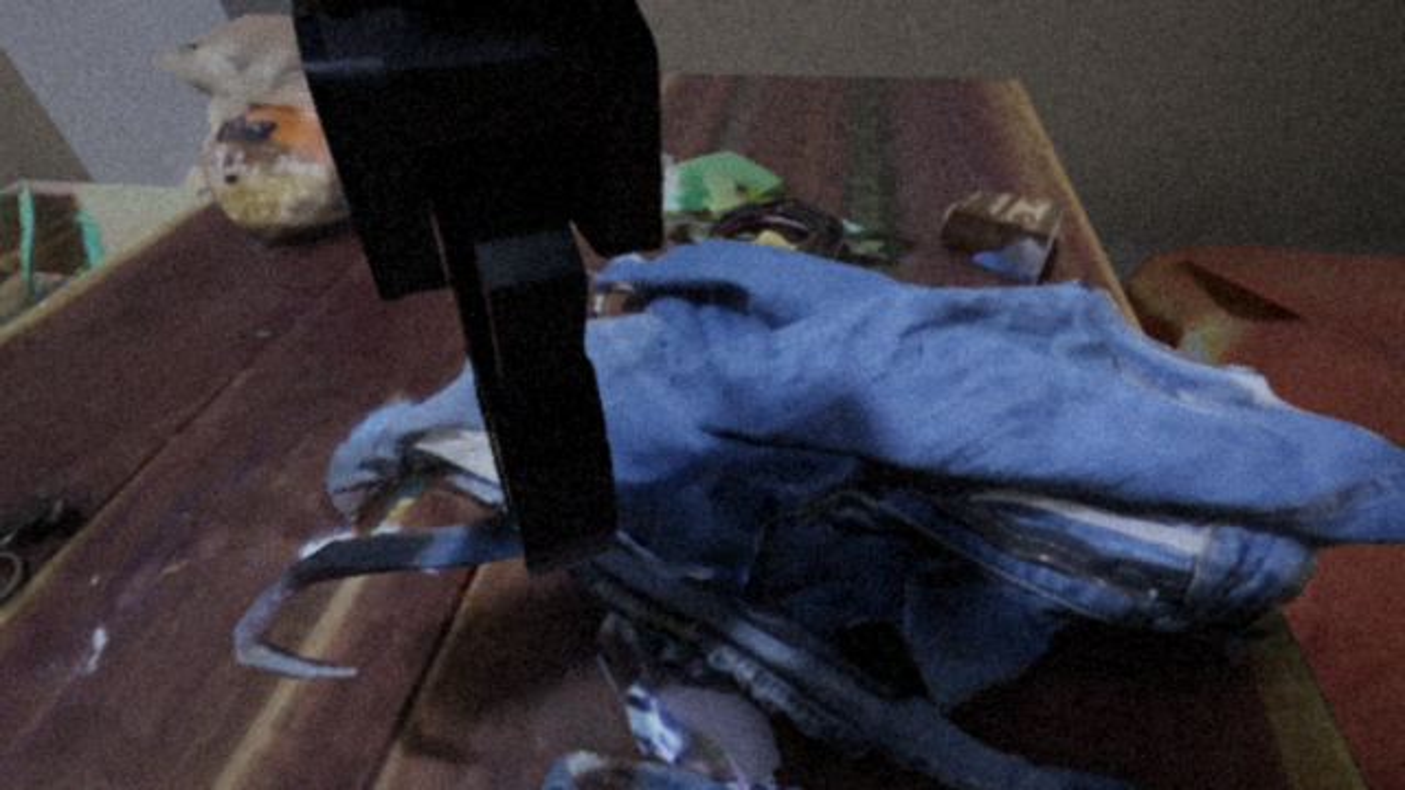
Operator: If I'm looking through this camera, how far away is the thin denim strip at 343,554?
Robot: 22.0 centimeters
Operator: With the gripper opened to 6 centimeters, will the brown small box fit between the fingers? Answer yes or no.
Robot: no
Operator: I'm trying to figure out if the long denim strip at 635,589 or the green packet is closer to the camera. Which?
Robot: the long denim strip
Operator: What depth would a depth sensor at the camera report for the crumpled blue jeans?
Robot: 28.6 centimeters
Operator: How far do you reckon the long denim strip at 635,589 is from the green packet at 705,196?
Robot: 38.0 centimeters
